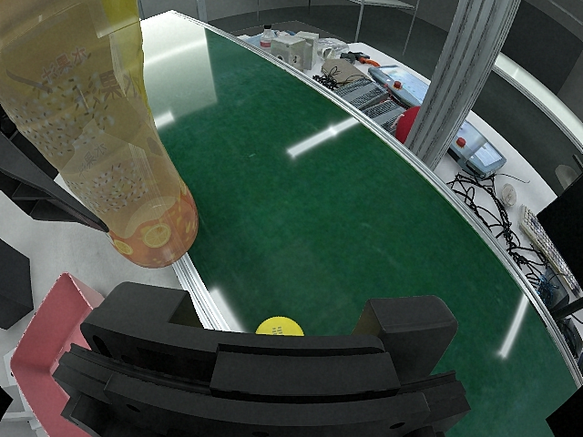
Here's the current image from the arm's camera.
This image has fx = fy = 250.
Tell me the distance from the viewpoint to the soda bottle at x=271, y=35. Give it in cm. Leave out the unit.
76.1
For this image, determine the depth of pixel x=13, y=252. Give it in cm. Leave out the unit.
31.5
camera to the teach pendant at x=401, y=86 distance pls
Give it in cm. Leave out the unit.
70.5
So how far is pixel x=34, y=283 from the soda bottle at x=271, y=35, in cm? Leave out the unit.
106.1
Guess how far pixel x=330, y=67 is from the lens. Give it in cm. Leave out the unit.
91.8
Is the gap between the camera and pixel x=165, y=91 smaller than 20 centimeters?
nope
